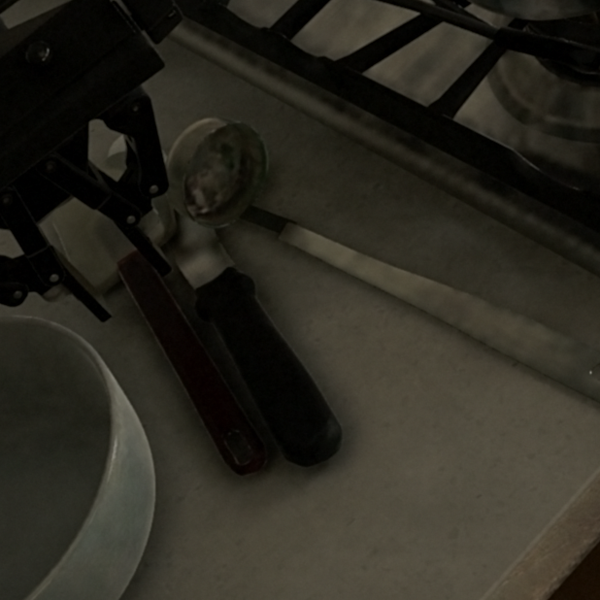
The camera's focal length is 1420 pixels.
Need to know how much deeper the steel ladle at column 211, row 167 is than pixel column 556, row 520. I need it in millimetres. ~179mm
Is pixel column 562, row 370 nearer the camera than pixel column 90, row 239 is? Yep
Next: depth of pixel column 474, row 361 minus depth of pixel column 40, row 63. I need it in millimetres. ~88mm
